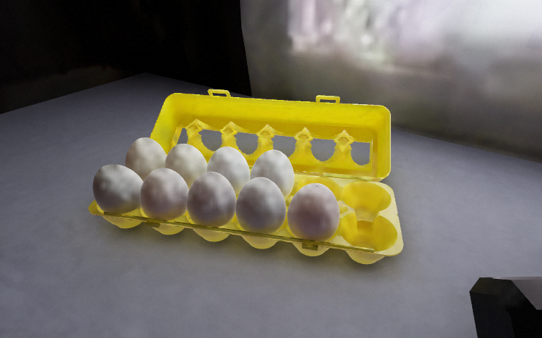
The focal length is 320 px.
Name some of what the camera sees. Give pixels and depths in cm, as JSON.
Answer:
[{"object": "white egg", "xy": [206, 195], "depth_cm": 24.7}]

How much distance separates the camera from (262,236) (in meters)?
0.245

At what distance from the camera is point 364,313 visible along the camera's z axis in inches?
8.61

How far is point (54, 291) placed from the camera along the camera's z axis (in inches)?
9.38

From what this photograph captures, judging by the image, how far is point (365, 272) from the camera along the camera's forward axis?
247mm

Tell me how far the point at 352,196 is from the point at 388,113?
0.347 feet

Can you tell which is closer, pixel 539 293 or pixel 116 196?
pixel 539 293

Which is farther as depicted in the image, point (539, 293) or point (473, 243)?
point (473, 243)

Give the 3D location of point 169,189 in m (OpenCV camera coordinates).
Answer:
(-0.083, 0.016, 0.256)

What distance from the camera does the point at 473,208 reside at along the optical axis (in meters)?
0.309

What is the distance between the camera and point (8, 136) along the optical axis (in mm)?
465

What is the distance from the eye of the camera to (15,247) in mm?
277

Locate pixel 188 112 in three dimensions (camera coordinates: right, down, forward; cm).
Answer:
(-10.8, -7.4, 41.3)

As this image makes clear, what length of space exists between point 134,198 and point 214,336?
5.31 inches

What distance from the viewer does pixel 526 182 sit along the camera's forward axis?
13.53 inches

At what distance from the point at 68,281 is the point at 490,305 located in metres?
0.275

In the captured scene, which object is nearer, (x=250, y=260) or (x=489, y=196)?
(x=250, y=260)

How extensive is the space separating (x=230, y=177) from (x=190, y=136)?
0.107 m
